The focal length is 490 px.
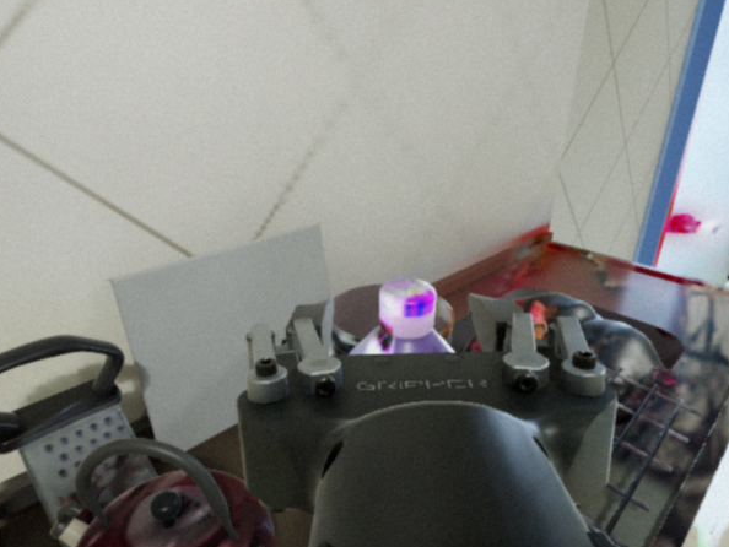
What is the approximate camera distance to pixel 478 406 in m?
0.093

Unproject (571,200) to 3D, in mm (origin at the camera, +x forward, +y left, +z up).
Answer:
(1410, -591, 208)

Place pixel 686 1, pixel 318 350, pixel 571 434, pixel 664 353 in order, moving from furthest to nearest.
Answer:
pixel 686 1 → pixel 664 353 → pixel 318 350 → pixel 571 434

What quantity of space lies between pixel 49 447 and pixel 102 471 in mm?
64

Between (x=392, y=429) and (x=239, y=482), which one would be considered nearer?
(x=392, y=429)

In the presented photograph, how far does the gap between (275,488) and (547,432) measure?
63 millimetres

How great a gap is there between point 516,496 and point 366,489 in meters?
0.022

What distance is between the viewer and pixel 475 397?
11.8 cm

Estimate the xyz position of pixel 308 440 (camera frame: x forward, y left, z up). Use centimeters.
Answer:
(10.6, 1.2, -3.6)

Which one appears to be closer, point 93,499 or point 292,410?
point 292,410

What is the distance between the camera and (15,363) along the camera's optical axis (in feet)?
1.332

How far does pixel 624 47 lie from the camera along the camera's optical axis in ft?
4.450

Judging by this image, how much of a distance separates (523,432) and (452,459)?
2.3 centimetres

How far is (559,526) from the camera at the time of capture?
0.218 feet

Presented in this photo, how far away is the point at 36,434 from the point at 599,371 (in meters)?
0.478

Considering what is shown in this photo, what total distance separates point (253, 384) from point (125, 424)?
0.447m

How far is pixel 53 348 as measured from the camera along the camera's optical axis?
1.393 feet

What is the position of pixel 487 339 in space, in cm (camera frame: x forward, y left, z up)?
(18.8, -4.7, -2.5)

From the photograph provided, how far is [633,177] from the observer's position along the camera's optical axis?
1750mm

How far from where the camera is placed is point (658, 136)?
1.813 metres

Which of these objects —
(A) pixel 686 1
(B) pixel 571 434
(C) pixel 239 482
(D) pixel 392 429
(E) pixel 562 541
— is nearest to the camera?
(E) pixel 562 541

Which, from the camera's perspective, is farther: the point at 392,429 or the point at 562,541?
the point at 392,429

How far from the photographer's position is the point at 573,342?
132 millimetres
